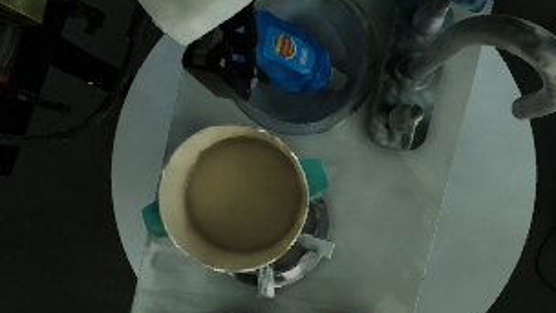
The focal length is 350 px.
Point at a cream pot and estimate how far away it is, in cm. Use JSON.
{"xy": [224, 193], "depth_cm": 34.8}
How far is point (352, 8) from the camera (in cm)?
36.9
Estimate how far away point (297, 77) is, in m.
0.366
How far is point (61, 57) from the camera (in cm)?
86.0
